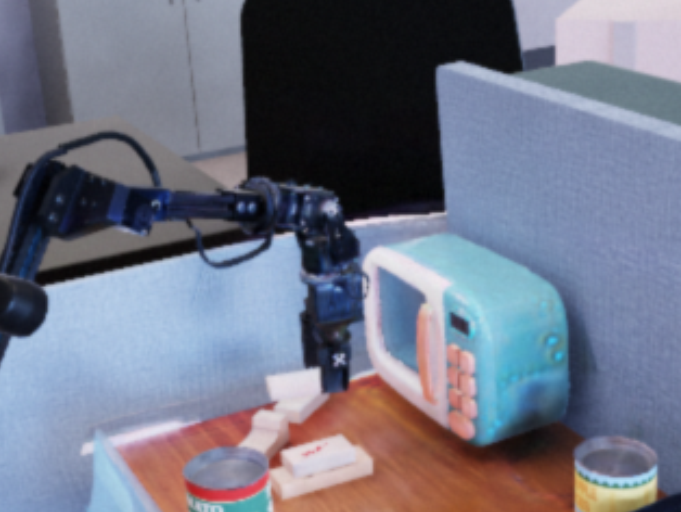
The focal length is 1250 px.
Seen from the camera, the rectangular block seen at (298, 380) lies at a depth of 1.26 m.
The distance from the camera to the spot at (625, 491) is 1.00 m.
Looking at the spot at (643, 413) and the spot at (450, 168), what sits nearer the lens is the spot at (643, 413).
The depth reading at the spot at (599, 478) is 1.00 m.
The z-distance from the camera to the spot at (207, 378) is 1.41 m.
